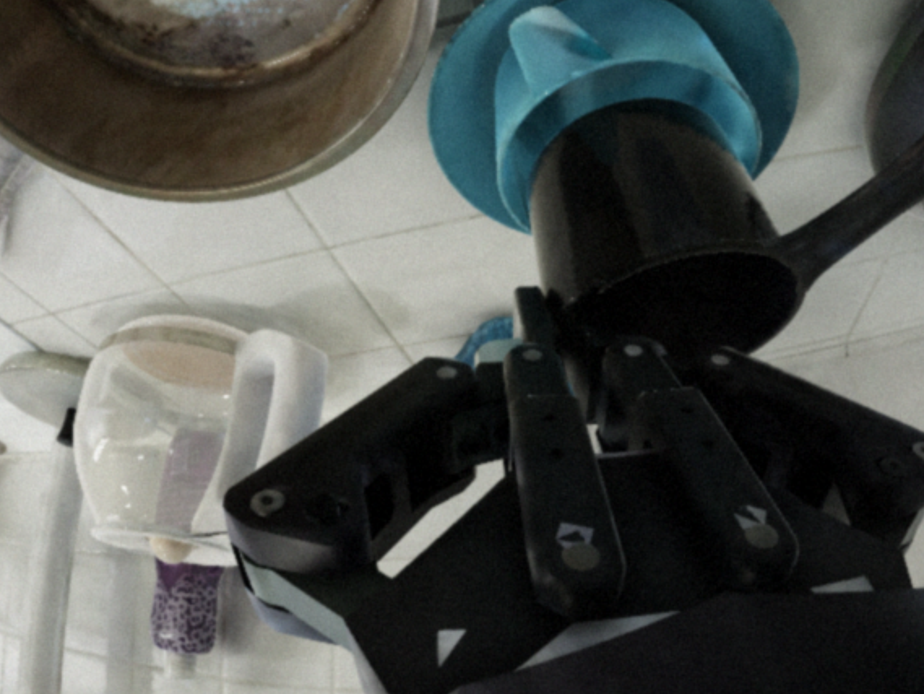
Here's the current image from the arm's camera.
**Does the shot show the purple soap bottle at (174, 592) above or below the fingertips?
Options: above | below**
below

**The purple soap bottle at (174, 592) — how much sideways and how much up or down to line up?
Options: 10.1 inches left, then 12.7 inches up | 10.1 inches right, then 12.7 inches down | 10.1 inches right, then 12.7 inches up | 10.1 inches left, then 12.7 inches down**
10.1 inches left, then 12.7 inches down

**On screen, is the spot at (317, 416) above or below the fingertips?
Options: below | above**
below

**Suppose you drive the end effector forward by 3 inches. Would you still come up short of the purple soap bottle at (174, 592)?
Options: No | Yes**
Yes

